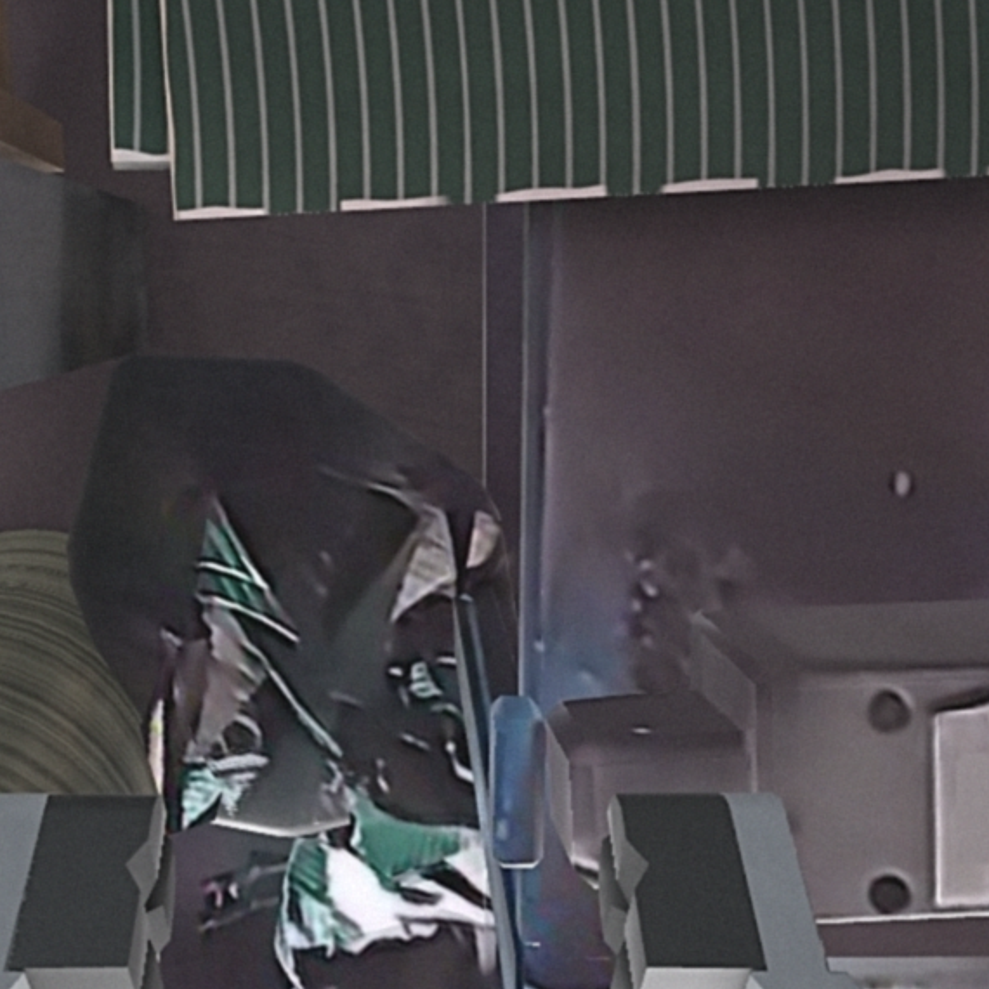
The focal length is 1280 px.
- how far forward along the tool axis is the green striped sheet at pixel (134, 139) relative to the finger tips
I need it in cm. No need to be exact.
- about 29 cm
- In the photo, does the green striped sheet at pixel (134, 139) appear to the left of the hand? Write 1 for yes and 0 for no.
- 1
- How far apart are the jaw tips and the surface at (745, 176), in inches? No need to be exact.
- about 12 in
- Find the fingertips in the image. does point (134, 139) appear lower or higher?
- higher
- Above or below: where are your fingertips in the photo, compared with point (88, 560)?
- below
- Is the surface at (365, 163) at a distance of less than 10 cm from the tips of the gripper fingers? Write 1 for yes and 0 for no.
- 0
